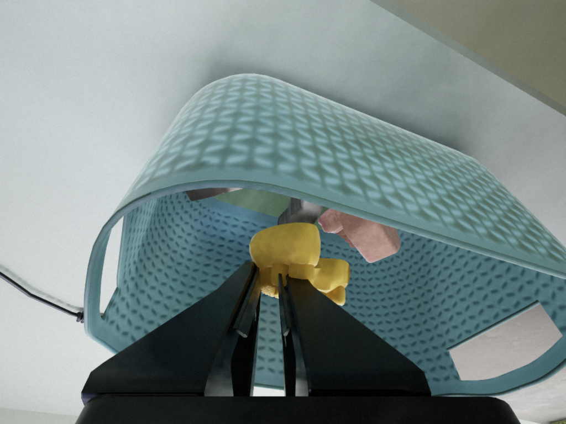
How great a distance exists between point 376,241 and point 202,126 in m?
0.102

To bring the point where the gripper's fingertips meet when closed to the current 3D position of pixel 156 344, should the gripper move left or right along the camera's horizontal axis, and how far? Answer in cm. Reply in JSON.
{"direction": "left", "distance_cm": 2.1}

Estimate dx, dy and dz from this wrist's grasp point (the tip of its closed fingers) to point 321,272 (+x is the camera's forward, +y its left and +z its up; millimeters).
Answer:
(12, -21, 0)

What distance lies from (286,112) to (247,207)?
4.01 inches

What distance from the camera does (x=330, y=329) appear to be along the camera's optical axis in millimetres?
74

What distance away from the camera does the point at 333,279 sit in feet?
0.486

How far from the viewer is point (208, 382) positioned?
60 mm

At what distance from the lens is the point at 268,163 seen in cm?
7.5

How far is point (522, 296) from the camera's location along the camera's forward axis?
0.144m

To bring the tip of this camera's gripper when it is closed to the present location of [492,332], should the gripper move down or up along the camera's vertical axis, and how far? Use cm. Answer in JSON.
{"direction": "down", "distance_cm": 8.4}

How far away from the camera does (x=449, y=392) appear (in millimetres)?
164

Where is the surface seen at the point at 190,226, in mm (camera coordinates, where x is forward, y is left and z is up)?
(188, 50, -8)

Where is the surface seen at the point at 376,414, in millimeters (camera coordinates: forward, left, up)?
(53, -14, -31)

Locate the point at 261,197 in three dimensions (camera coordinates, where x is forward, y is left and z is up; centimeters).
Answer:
(19.1, 1.2, 0.8)

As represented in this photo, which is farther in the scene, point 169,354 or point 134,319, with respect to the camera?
point 134,319

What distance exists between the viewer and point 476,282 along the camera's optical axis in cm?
16.6

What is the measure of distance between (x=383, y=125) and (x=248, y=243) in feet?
0.342

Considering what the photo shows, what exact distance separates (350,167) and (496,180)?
81 millimetres

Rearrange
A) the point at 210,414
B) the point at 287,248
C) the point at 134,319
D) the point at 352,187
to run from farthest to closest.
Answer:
the point at 134,319, the point at 287,248, the point at 352,187, the point at 210,414

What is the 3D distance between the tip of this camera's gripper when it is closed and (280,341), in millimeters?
53

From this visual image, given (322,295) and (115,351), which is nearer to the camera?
(322,295)

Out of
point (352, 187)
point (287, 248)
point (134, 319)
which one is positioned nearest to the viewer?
point (352, 187)

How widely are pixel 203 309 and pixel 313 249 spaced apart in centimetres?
4.0

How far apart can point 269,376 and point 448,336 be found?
9.1cm

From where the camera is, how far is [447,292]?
18.0 centimetres

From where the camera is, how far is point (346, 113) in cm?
12.4

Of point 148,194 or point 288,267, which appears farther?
point 288,267
